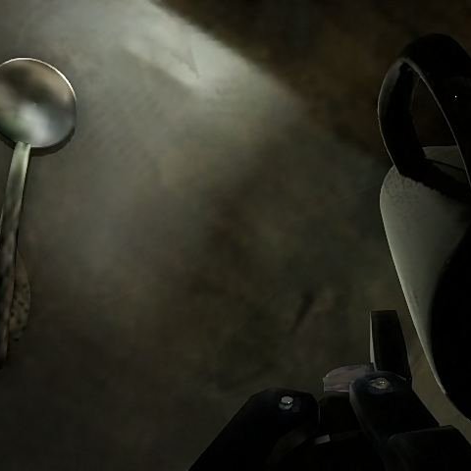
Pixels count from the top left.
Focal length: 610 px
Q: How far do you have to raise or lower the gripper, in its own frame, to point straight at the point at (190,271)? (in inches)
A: Shift 1.5 inches down.
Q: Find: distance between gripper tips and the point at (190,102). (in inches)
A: Something like 7.8 inches.
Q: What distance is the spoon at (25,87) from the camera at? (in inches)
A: The spoon sits about 11.4 inches away.
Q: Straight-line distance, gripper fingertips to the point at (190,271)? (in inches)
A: Close to 7.8 inches.
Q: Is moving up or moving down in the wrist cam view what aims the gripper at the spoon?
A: The gripper should go up.
